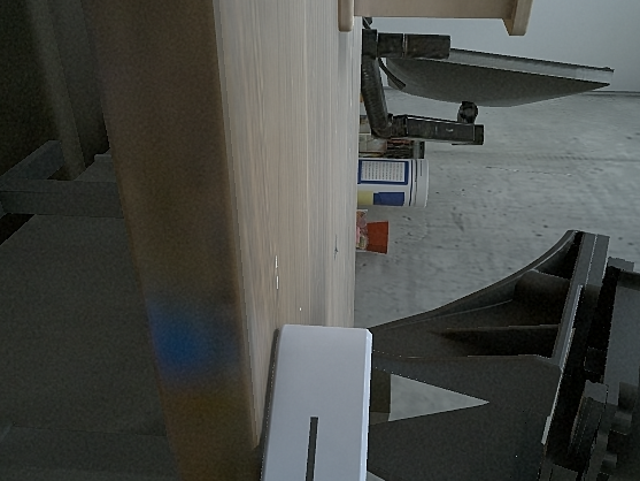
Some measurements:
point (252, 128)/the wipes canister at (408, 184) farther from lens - the wipes canister at (408, 184)
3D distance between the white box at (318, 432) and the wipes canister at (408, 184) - 1095 millimeters
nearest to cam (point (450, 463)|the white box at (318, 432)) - the white box at (318, 432)
